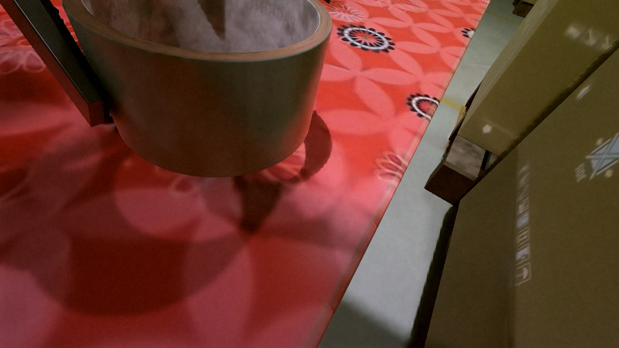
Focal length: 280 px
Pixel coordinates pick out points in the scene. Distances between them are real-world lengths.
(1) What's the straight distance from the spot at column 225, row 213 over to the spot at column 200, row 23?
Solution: about 93 mm
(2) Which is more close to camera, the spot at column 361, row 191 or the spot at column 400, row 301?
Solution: the spot at column 361, row 191
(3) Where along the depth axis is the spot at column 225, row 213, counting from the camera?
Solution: about 130 mm
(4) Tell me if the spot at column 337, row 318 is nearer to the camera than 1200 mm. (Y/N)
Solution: Y
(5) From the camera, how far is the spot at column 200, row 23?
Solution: about 135 mm
